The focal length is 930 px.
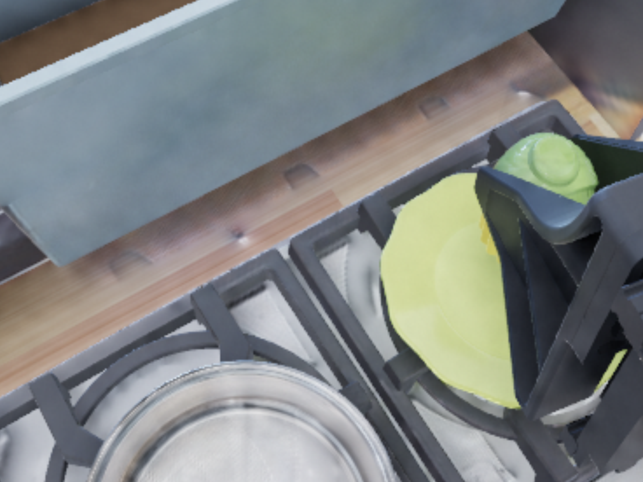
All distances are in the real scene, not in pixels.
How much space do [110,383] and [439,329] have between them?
119mm

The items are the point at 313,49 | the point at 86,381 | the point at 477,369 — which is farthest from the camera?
the point at 86,381

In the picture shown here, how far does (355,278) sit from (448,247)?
0.137 feet

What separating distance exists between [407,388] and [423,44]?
0.415 ft

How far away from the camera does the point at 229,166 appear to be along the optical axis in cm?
33.4

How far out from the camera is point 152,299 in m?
0.376

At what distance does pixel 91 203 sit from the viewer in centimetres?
29.7

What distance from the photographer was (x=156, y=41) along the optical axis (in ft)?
0.756

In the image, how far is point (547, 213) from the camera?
235mm

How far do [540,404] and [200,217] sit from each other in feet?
0.615

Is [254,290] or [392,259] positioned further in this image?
[254,290]

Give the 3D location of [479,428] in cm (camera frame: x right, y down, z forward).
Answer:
(5.7, 6.8, 33.6)

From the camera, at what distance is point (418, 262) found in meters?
0.343

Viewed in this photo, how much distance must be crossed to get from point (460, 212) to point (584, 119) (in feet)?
0.339

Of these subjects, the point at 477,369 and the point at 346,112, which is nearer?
the point at 477,369

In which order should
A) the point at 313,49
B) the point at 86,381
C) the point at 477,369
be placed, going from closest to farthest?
the point at 313,49 < the point at 477,369 < the point at 86,381

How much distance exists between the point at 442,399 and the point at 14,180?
0.553 feet

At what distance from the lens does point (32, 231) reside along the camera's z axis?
291 mm

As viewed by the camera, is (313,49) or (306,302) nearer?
(313,49)

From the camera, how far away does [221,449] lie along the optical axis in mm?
320

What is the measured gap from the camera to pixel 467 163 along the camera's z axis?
389 mm

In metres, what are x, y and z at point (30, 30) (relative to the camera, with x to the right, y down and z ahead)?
(-0.081, -0.059, 0.259)

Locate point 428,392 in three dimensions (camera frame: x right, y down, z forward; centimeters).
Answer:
(3.9, 5.5, 34.0)
